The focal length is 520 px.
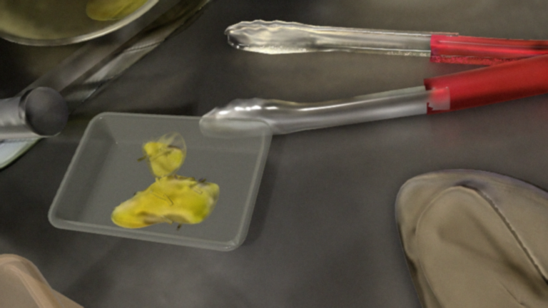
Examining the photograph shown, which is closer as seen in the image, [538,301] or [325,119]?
[538,301]

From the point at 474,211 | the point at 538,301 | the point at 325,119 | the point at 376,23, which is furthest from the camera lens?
the point at 376,23

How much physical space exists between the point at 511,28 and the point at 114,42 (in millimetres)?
354

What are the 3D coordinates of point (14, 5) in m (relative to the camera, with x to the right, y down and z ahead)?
(-0.266, -0.153, 0.535)

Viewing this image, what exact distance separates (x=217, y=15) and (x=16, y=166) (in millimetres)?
232

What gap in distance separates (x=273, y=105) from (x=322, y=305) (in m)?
0.149

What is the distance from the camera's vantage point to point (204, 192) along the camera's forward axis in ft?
1.290

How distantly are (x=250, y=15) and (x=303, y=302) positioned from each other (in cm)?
28.3

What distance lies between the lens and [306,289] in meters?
0.339

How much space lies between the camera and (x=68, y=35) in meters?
0.492

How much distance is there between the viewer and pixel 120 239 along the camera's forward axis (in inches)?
15.55

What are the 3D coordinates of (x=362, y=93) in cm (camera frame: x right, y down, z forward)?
(7.0, -4.8, 41.5)

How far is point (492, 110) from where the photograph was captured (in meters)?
0.378

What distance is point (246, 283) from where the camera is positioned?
351mm

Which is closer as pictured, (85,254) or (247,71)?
(85,254)

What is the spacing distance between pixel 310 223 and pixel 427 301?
0.097 m

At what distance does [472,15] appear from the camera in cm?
43.1

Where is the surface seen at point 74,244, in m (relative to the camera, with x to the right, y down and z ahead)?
(-0.154, 0.070, 0.402)

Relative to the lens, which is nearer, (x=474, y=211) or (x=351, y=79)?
(x=474, y=211)

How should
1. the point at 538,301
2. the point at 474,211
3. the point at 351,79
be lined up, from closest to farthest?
the point at 538,301
the point at 474,211
the point at 351,79

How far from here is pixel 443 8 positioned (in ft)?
1.452

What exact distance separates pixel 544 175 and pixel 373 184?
0.110 metres

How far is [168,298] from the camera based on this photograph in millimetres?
359
